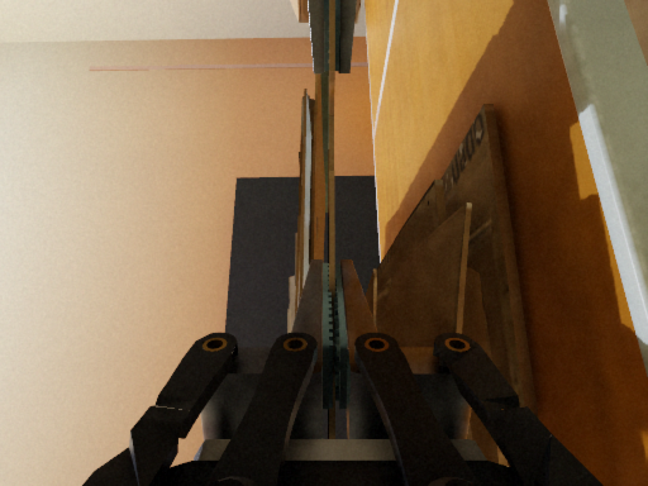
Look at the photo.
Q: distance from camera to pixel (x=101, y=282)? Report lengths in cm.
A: 182.5
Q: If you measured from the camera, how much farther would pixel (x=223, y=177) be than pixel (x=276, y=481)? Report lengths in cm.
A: 194.2
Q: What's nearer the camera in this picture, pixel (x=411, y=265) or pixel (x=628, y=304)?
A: pixel (x=628, y=304)
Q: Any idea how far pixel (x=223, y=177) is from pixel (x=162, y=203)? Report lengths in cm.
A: 30.2
